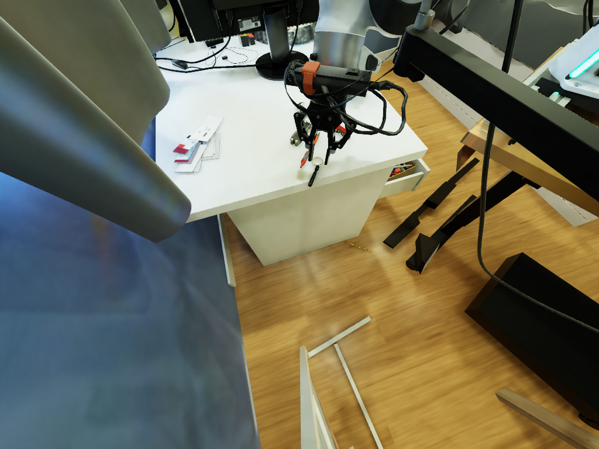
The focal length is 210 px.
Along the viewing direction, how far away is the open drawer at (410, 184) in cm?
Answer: ~93.5 cm
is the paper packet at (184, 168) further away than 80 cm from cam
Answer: no
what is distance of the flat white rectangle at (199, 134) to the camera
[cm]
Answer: ~62.9 cm
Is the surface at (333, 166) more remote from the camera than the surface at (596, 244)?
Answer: no
